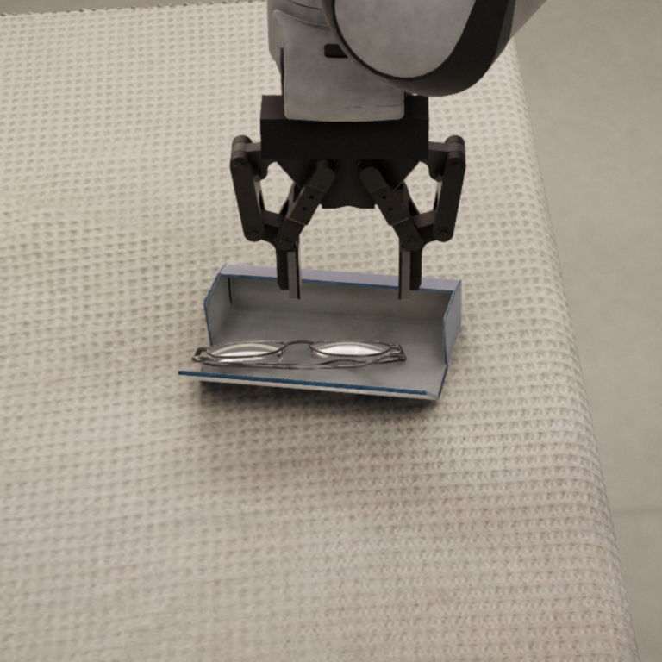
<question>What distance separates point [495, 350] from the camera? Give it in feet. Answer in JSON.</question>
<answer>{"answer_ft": 4.5}</answer>
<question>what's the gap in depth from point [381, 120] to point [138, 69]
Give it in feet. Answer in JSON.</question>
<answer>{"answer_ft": 1.9}</answer>
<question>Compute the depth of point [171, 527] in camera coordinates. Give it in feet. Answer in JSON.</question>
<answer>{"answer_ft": 4.1}</answer>
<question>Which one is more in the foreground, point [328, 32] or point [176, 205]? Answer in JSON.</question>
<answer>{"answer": "point [328, 32]"}</answer>
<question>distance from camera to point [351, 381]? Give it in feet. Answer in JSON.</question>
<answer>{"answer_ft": 4.5}</answer>
